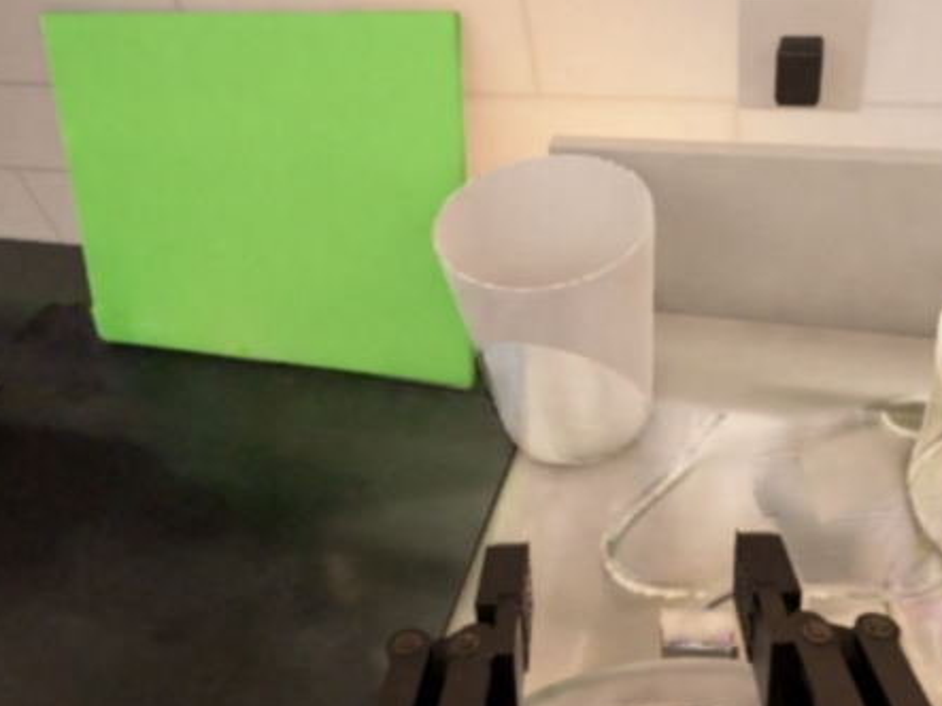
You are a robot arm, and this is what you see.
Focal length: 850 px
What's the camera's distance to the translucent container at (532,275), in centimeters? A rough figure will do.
Looks like 68 cm.

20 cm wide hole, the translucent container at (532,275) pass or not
yes

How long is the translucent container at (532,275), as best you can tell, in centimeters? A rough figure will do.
23 cm, roughly.

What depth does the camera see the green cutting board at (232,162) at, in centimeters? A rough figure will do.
Approximately 71 cm.

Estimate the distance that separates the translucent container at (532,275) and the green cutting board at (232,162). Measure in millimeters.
Close to 274 mm.

